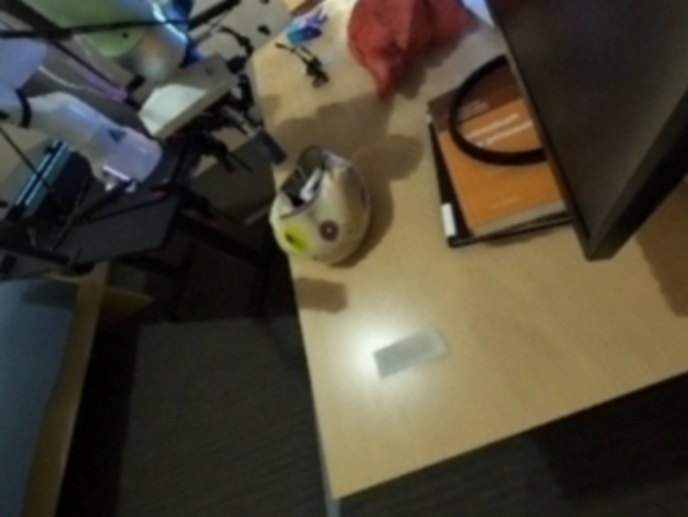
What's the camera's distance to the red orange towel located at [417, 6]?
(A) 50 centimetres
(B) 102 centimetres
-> (A)
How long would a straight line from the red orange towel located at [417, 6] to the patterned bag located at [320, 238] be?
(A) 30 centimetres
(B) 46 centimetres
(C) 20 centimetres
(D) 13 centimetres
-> (B)
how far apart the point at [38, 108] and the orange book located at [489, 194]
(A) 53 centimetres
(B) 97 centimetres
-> (B)
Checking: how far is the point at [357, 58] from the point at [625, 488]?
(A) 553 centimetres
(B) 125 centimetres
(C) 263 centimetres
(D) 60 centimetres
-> (B)
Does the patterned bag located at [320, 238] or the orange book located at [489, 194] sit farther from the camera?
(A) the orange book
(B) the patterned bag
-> (B)
